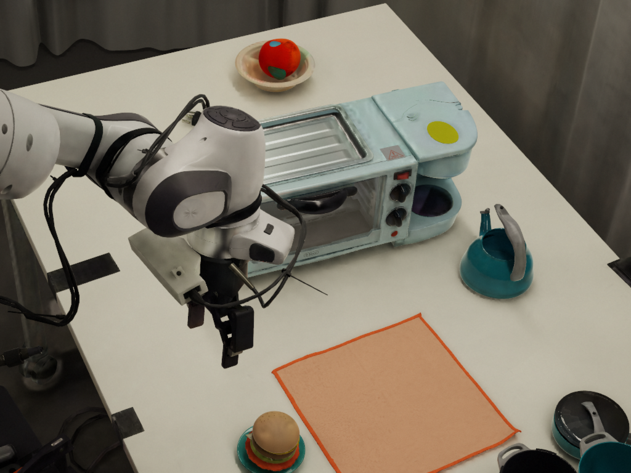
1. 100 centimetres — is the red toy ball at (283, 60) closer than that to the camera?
No
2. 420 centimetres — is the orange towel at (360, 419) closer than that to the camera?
Yes
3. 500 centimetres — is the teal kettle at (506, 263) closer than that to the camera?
Yes
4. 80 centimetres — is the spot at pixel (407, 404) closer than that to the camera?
No
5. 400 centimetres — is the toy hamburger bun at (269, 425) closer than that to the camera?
Yes
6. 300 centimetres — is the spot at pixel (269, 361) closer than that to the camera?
Yes
